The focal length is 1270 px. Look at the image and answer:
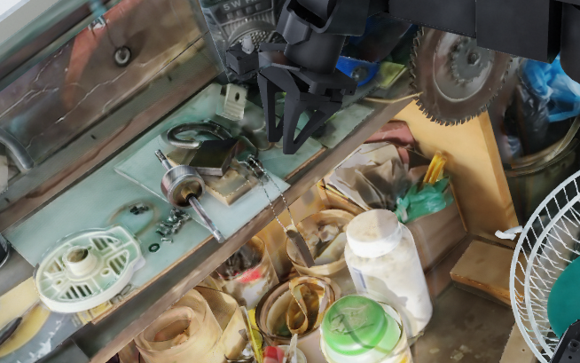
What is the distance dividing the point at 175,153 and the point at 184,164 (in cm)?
2.5

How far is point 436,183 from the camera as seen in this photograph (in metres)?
1.681

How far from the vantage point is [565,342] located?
86.1 centimetres

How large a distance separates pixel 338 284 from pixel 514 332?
25.5 cm

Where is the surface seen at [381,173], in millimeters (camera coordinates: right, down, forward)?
(124, -11, 1713)

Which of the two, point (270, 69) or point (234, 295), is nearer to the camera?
point (270, 69)

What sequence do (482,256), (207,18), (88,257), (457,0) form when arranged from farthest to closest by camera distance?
(482,256) > (207,18) > (88,257) > (457,0)

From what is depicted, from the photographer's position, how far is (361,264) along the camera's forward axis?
5.204 ft

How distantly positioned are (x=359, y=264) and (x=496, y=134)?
33.4 cm

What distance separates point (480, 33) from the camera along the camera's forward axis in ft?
4.167

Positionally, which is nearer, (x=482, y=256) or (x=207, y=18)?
(x=207, y=18)

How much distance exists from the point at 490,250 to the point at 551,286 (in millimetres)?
128

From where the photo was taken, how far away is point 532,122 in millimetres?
1784

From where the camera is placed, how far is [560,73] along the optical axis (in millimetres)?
1791

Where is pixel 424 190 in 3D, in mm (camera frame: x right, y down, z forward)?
(177, 12, 1676)

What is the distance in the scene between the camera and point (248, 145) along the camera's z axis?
142.6cm

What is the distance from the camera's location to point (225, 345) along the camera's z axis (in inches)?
64.11
